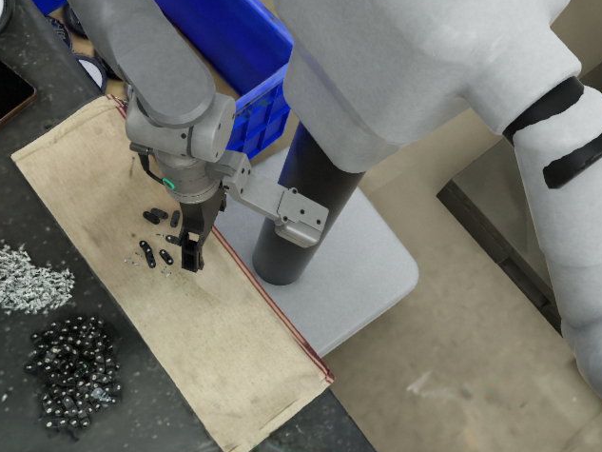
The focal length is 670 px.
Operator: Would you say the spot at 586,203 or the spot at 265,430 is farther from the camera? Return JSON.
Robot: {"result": "spot at 265,430"}
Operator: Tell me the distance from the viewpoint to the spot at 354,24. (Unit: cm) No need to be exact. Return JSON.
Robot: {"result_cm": 67}
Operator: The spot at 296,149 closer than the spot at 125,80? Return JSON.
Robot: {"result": false}
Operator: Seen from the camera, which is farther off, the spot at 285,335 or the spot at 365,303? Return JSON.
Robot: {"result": "spot at 365,303"}
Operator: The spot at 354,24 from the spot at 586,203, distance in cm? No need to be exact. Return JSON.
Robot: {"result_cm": 28}
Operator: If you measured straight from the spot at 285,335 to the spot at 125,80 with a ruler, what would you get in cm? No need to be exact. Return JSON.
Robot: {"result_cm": 40}
